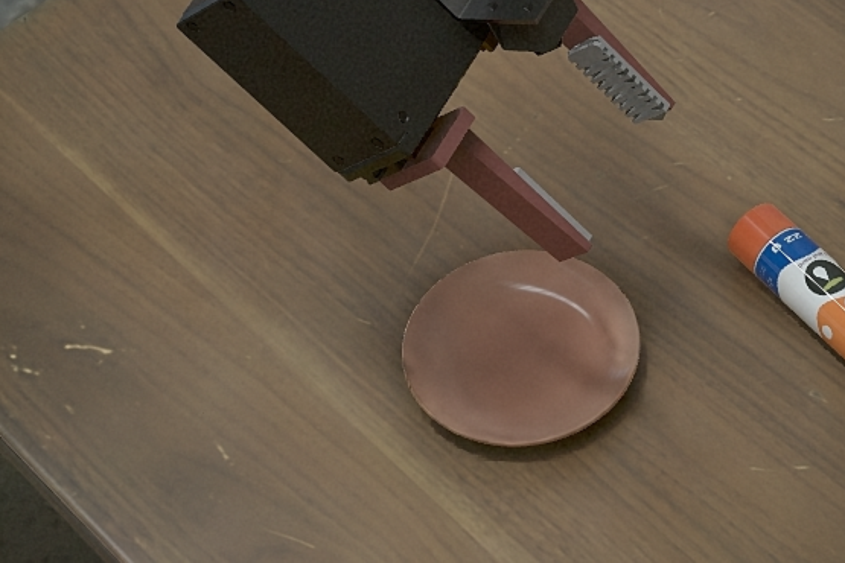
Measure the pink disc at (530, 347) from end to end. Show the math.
Actual size: about 9.8 cm
Edges: (401, 347), (639, 347)
Size in pixels = 639 - 401 = 238 px
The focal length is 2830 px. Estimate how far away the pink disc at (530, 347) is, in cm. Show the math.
Distance from the camera = focal length * actual size / size in pixels = 2830 * 9.8 / 238 = 116.5 cm
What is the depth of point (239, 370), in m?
1.187
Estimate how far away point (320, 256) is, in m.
1.220
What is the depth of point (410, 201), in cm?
123.4
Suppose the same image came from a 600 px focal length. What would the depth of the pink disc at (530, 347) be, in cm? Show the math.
Distance from the camera = focal length * actual size / size in pixels = 600 * 9.8 / 238 = 24.7 cm
